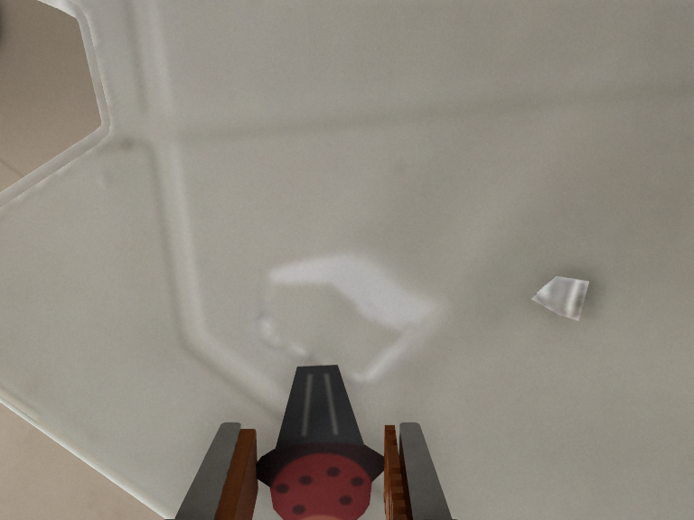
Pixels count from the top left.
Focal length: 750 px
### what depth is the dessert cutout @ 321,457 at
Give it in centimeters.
14.7

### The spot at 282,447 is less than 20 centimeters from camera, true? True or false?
True.

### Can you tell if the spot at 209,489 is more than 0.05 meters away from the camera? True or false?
True.

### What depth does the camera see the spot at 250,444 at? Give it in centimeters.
14.2

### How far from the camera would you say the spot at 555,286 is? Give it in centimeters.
16.7

